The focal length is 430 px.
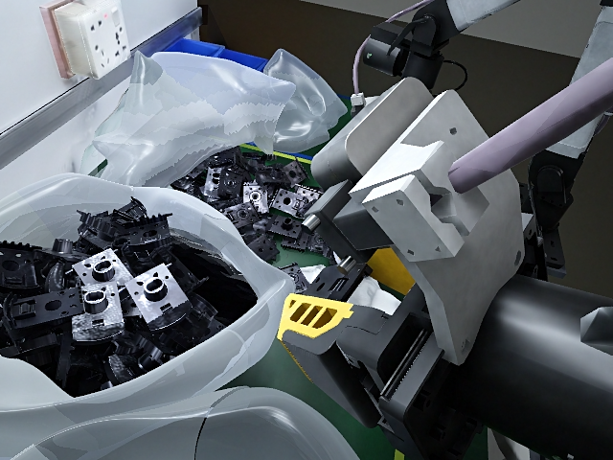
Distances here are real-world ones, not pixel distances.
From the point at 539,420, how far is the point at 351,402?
73 millimetres

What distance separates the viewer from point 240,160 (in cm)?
71.7

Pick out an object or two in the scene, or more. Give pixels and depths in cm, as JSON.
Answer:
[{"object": "white wall power socket", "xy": [100, 37], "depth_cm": 57.9}]

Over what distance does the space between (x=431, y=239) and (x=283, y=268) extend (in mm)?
521

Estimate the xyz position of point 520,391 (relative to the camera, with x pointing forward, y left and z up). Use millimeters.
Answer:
(129, -65, -49)

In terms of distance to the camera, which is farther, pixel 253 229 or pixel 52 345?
pixel 253 229

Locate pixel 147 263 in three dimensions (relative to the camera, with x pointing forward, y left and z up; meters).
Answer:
(0.423, 0.159, -0.033)

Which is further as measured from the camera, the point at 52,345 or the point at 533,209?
the point at 533,209

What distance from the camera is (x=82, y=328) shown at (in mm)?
344

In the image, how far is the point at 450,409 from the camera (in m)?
0.151

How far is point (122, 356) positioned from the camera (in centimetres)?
35.1

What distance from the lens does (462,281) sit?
125 millimetres

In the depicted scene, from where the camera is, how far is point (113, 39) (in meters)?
0.607

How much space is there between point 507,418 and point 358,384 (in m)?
0.056

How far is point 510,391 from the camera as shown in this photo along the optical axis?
0.431ft

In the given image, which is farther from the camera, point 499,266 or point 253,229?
point 253,229

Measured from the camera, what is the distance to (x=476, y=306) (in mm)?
135

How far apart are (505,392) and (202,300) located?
32.2 centimetres
